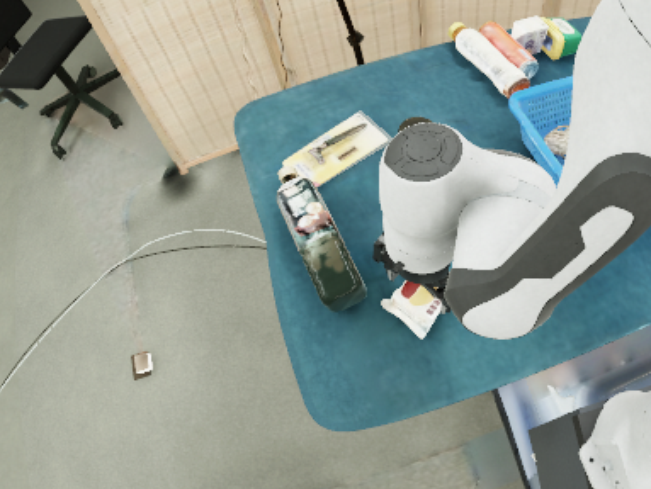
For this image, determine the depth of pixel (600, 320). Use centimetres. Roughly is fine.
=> About 69 centimeters
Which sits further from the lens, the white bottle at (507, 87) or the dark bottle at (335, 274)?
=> The white bottle
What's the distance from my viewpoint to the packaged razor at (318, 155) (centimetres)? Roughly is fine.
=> About 89 centimeters
